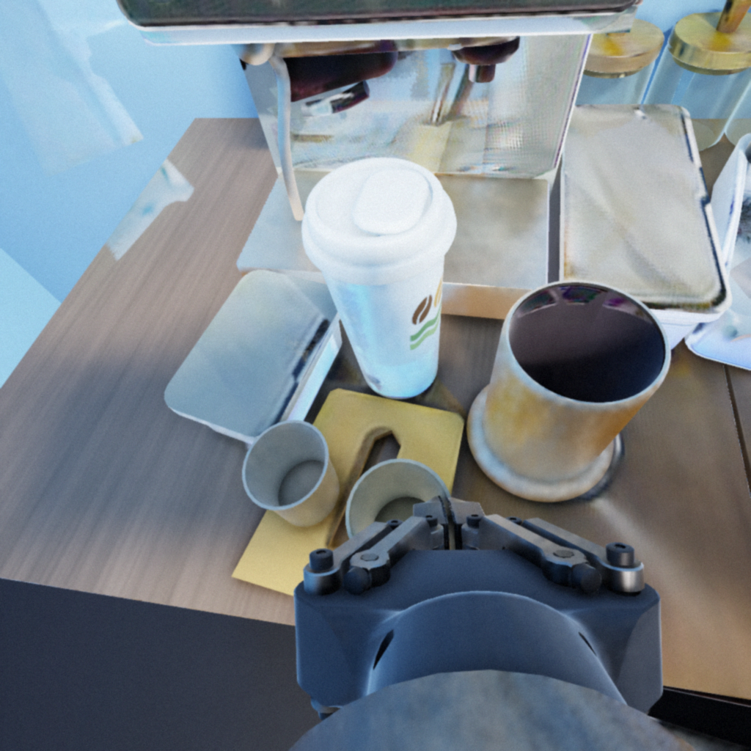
Which of the cylindrical container located at (579, 348) and the white paper cup is the camera farther from? Use a full sentence. Seen from the camera, of the cylindrical container located at (579, 348) and the white paper cup the further one is the cylindrical container.
For my lab report, what is the width of the cylindrical container located at (579, 348)? Use a full sentence. For the cylindrical container located at (579, 348), the width is 8.2 centimeters.
how long the cylindrical container located at (579, 348) in real life
Use a full sentence. From one end to the other, the cylindrical container located at (579, 348) is roughly 15.8 centimeters.
How wide is the small grey container located at (284, 451) where the fingers would close on it? Use a full sentence. The width across the small grey container located at (284, 451) works out to 5.7 centimeters.
